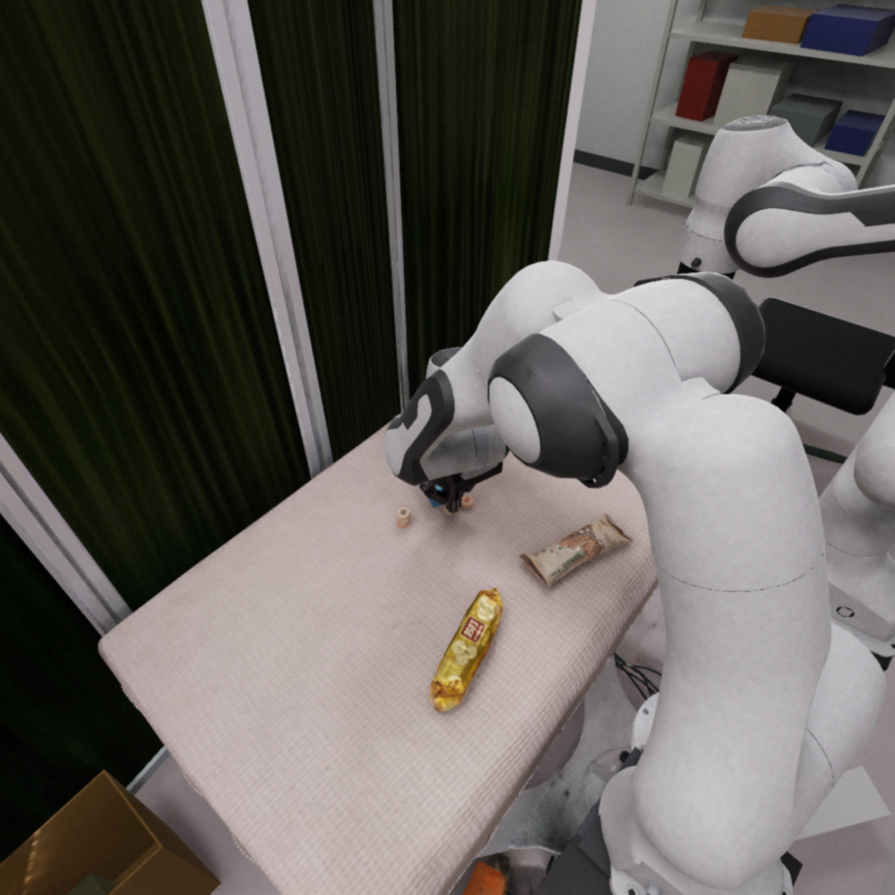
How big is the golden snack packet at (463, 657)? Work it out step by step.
Actual span ≈ 20.2 cm
Edges: (436, 710), (498, 592)
Span in the image = √((498 − 436)² + (710 − 592)²) = 133 px
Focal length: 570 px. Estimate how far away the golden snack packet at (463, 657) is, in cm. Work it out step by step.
Depth = focal length × actual span ÷ span in the image = 570 × 20.2 ÷ 133 = 86.6 cm
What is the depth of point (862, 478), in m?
0.696
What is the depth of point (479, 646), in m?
0.846
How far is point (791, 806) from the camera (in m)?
0.399
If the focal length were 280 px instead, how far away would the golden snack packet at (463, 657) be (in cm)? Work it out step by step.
Depth = focal length × actual span ÷ span in the image = 280 × 20.2 ÷ 133 = 42.5 cm
